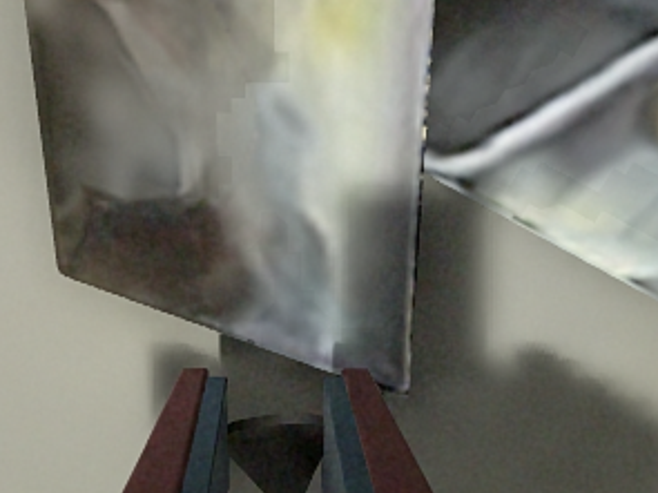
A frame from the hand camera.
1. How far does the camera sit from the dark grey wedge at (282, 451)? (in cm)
8.5cm.
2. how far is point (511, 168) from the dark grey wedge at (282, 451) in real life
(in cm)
6.3cm.
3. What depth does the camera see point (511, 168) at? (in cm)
10.3cm.
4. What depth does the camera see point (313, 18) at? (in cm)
8.9cm.
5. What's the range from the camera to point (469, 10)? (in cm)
9.5cm.
